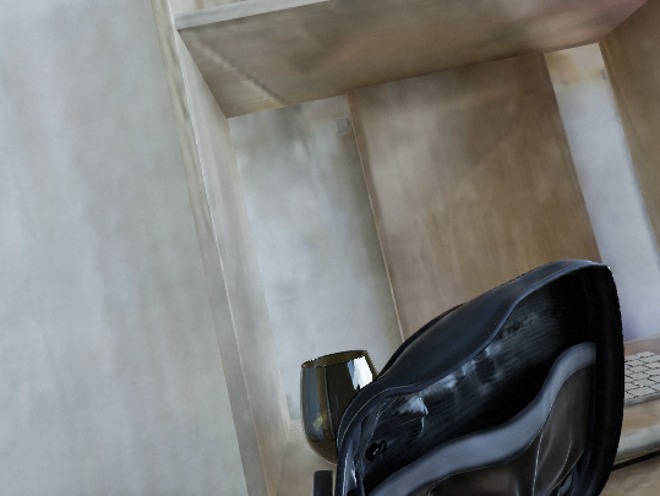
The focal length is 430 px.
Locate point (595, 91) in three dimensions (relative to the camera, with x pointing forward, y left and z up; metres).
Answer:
(0.697, -0.434, 0.256)

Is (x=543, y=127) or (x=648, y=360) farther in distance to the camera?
(x=543, y=127)

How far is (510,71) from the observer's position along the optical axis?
2.111ft

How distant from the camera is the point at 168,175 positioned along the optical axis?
0.674 metres

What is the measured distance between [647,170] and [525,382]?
21.11 inches

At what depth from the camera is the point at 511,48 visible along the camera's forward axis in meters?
0.614

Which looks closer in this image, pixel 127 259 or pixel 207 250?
pixel 207 250

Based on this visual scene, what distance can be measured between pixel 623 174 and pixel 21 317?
0.971 metres

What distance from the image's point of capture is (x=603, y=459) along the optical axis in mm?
281

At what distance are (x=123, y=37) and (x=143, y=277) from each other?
39.3 cm

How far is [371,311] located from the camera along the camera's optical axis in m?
0.663

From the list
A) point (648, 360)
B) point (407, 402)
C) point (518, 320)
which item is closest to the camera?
point (407, 402)

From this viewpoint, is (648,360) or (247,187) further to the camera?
(247,187)

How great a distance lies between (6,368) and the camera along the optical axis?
647mm

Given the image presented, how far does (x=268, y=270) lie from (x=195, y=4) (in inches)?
15.21

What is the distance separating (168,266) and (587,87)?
2.404ft

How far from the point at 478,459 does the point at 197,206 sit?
30.0cm

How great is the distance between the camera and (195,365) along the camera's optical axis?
25.68 inches

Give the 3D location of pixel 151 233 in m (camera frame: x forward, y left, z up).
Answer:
(0.666, 0.280, 0.023)

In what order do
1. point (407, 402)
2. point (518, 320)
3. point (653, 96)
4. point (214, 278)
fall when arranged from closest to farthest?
point (407, 402)
point (518, 320)
point (214, 278)
point (653, 96)

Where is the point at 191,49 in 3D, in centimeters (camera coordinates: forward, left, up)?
(44.7, 14.6, 20.9)

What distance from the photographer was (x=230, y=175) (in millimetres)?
558

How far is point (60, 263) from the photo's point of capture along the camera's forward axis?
660 mm
